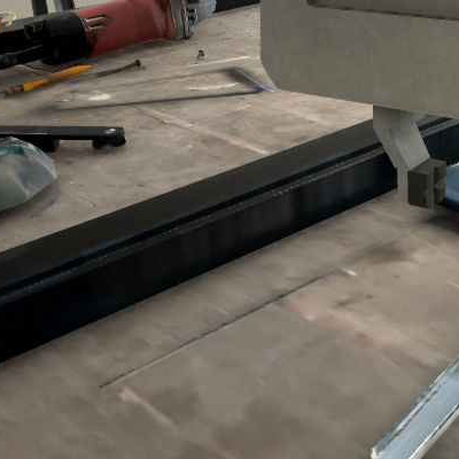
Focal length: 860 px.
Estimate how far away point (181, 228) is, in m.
0.48
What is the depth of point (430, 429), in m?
0.36
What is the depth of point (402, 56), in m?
0.34
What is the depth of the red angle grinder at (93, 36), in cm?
91.0
